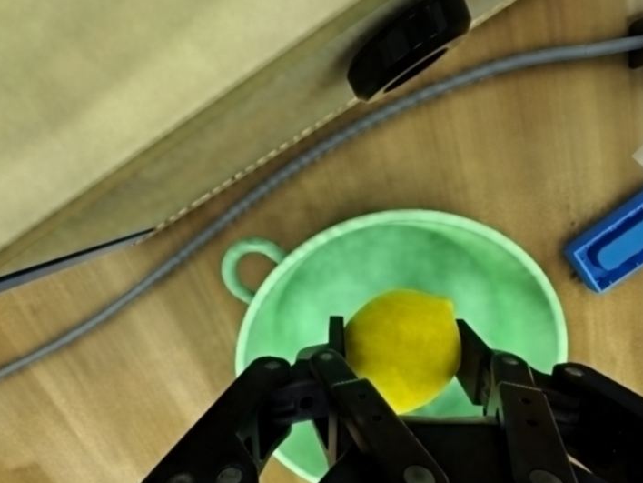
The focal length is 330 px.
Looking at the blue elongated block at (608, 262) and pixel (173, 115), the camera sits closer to pixel (173, 115).
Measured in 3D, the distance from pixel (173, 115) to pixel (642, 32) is 21.6 centimeters.
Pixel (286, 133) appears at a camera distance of 15.0 centimeters.
